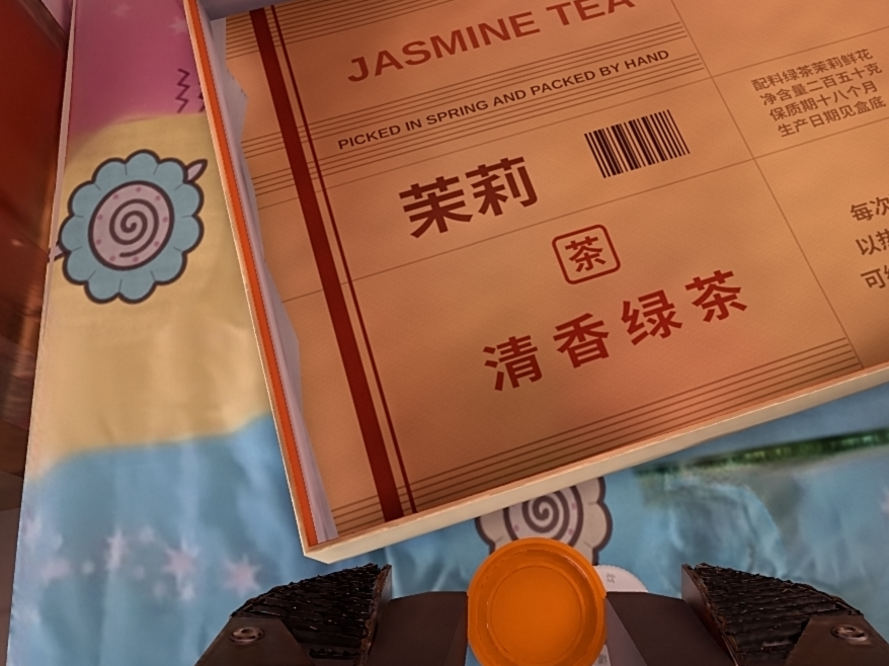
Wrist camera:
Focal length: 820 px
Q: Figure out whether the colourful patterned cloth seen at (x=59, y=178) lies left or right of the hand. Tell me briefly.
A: Hmm, left.
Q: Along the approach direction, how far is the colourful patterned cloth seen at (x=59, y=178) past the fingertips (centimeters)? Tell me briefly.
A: That'd be 13 centimeters.
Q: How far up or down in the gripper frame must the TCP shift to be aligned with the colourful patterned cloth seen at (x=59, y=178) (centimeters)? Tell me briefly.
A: Shift 12 centimeters up to line up.
